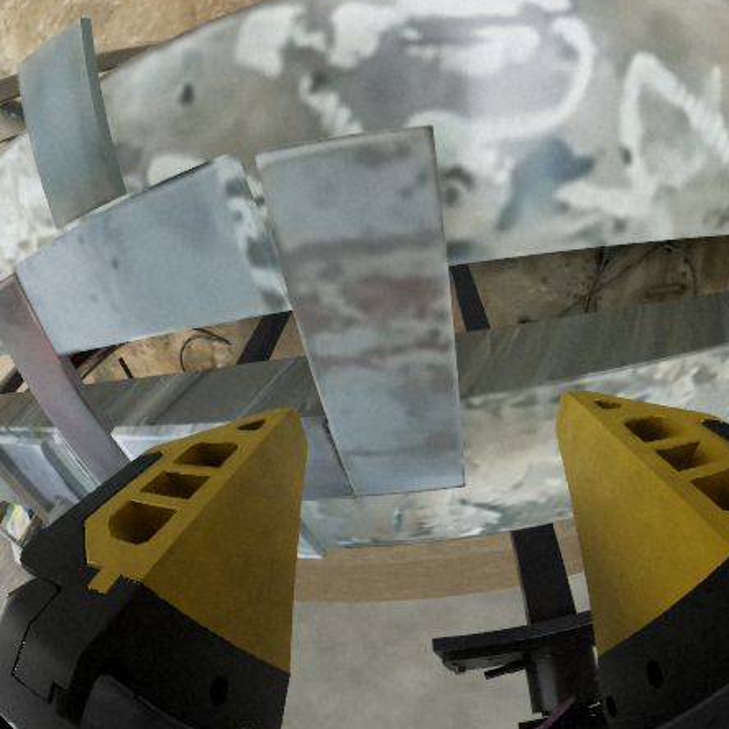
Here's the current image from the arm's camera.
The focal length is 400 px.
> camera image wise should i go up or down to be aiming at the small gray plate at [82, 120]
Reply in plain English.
Up from the camera's view.
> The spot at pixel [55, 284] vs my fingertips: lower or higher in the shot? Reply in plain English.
The spot at pixel [55, 284] is higher in the shot.
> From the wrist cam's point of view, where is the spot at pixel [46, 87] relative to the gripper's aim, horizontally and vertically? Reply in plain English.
10.5 cm left and 9.4 cm up should do it.
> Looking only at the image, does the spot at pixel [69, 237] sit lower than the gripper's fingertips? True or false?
False.
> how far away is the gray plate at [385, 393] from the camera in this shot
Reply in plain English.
I'd say 11.4 cm.
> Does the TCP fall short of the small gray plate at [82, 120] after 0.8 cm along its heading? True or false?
true
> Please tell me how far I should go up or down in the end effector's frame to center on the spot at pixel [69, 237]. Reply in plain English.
Looks like 4.8 cm up.
